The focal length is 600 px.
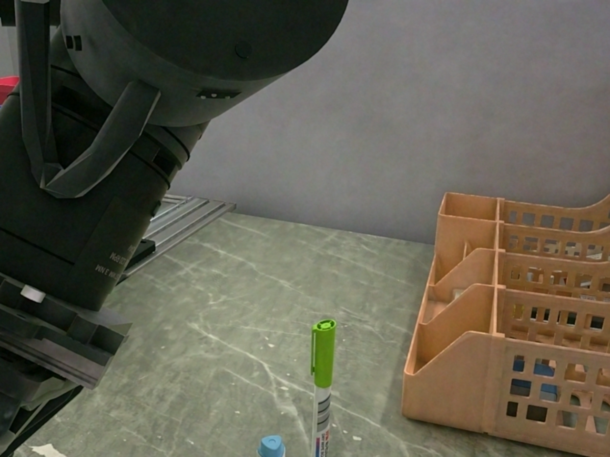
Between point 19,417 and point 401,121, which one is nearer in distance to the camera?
point 19,417

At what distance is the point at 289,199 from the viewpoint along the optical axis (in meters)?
0.91

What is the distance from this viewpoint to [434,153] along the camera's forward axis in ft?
2.65

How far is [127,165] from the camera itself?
0.18 metres

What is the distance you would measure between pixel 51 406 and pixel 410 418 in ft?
1.11

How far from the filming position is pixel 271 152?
89.5 cm

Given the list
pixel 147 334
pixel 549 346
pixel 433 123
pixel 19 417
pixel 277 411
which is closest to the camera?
pixel 19 417

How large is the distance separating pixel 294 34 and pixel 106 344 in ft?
0.31

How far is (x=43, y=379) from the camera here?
0.482 feet

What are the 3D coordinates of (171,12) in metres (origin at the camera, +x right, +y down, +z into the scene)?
(-0.025, -0.041, 0.112)

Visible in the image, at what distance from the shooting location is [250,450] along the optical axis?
0.45 m

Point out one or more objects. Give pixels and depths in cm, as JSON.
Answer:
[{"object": "orange divided rack", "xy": [479, 263], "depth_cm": 58.9}, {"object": "green pen cap", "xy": [324, 380], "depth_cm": 35.3}, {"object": "white pen", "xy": [318, 443], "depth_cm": 37.1}]

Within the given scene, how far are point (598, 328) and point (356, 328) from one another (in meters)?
0.24

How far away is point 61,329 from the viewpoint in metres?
0.16

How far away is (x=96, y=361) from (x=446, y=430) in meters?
0.38

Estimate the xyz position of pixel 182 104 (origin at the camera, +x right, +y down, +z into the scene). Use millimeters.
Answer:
(-29, -29, 139)

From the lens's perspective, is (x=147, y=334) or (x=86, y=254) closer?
(x=86, y=254)

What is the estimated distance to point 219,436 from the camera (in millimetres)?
458
